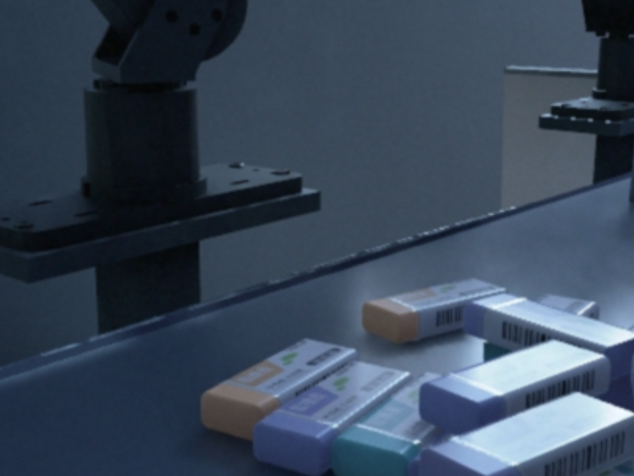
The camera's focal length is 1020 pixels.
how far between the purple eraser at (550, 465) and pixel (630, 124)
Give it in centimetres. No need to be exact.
76
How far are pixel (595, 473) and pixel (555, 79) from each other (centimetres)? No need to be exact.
132
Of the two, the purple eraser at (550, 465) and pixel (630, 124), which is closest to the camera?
purple eraser at (550, 465)
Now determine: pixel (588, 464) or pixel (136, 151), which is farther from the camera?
pixel (136, 151)
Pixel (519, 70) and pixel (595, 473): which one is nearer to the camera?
pixel (595, 473)
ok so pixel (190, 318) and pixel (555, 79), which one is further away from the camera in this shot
pixel (555, 79)
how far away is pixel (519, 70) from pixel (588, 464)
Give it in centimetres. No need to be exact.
135
